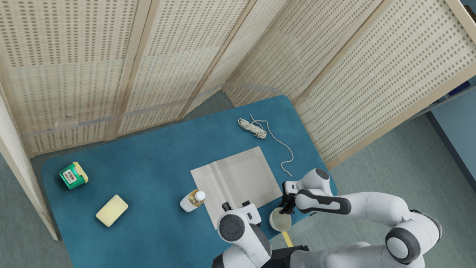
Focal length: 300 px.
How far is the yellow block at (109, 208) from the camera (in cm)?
120.0
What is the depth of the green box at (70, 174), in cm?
115.7
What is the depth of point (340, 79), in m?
1.70
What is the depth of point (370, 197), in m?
1.09
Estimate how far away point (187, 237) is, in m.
1.33
